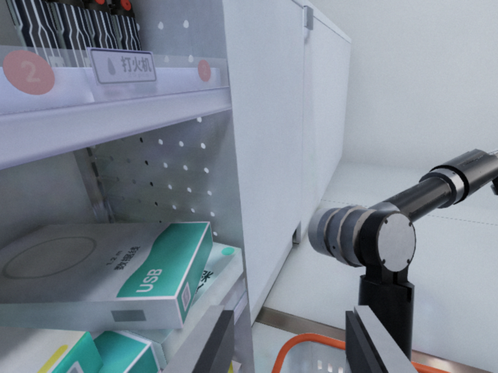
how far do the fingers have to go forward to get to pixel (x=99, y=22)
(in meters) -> 0.121 m
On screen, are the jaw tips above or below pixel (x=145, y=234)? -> below
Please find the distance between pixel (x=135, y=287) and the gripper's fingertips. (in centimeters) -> 16.2 cm
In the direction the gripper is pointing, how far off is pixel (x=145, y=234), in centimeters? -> 17.4 cm
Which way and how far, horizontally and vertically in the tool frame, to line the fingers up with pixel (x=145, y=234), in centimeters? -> 13.5 cm to the left, 1.1 cm down
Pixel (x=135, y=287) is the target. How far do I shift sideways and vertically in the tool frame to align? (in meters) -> 0.110 m to the left, 0.035 m down
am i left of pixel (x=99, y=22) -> no
